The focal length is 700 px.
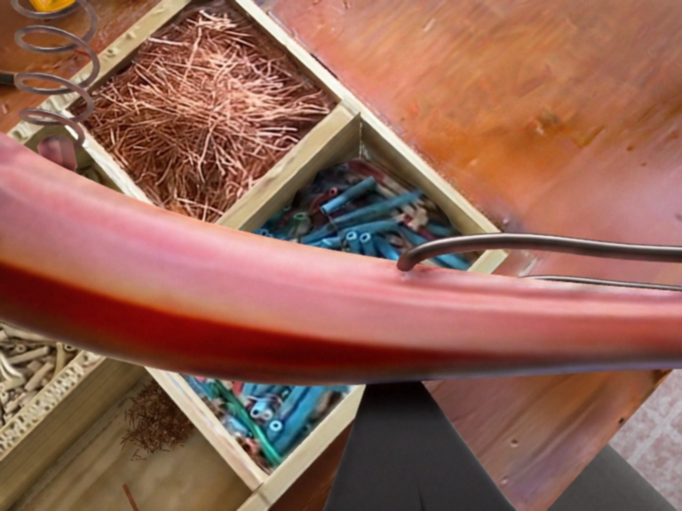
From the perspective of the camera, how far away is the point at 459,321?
0.234 feet

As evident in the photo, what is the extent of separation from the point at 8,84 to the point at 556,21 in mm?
223

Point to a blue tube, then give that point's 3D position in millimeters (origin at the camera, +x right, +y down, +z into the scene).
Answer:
(368,181), at (9, -24, 223)

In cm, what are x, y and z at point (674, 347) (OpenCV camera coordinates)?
(3.4, 0.9, 7.1)

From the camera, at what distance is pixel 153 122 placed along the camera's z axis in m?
0.215

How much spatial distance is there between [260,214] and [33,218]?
0.458 feet

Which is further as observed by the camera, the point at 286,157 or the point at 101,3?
the point at 101,3

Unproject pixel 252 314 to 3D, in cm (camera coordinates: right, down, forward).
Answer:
(-0.9, 0.6, 7.1)

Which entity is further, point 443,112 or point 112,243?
point 443,112

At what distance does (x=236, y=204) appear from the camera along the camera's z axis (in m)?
0.209

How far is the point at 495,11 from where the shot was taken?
0.287 meters

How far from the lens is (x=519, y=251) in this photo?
264 millimetres

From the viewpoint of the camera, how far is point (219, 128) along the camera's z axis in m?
0.214

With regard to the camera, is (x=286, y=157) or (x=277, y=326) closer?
(x=277, y=326)

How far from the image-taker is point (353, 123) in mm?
219

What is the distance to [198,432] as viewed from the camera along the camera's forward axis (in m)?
0.237

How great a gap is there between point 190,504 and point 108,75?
0.462 ft

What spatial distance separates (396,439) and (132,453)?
191mm

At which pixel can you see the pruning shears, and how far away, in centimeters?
(134, 265), 7.2 centimeters
